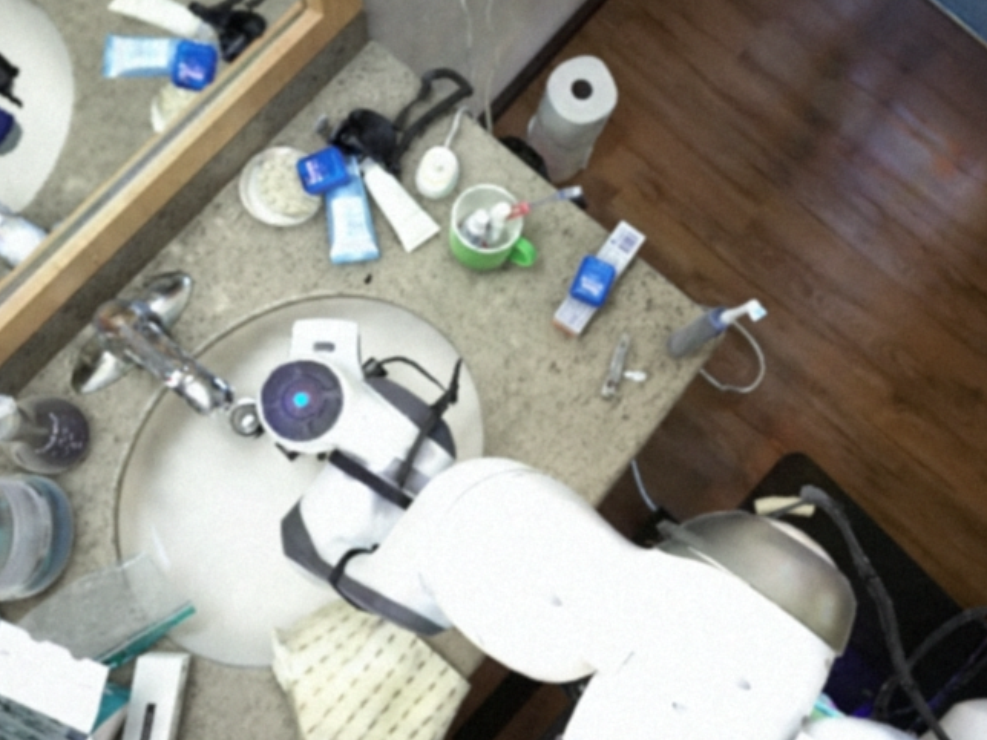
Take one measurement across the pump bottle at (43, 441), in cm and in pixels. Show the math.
Real span ≈ 7.7 cm
Edges: (30, 470), (65, 398)
Apparent span = sqrt((65 - 30)^2 + (470 - 398)^2) = 80 px
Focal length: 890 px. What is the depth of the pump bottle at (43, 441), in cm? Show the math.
Depth = focal length * real span / apparent span = 890 * 7.7 / 80 = 85.7 cm
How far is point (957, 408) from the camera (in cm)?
205.7
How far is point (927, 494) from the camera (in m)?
2.00
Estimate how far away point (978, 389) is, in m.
2.08
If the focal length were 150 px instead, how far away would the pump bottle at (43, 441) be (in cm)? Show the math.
Depth = focal length * real span / apparent span = 150 * 7.7 / 80 = 14.4 cm
